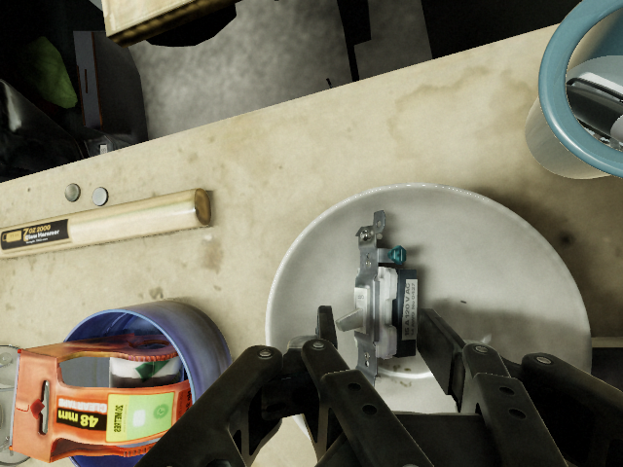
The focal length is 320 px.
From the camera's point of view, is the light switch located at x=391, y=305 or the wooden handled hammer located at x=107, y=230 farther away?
the wooden handled hammer
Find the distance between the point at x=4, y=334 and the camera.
28.8 cm
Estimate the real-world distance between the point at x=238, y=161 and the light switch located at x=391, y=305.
14.6 cm
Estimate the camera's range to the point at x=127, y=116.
118.8 cm
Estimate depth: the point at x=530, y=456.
6.7 cm
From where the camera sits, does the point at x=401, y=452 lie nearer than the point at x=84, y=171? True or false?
true
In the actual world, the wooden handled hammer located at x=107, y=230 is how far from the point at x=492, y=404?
25.2 cm
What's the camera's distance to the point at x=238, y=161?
23.5 cm
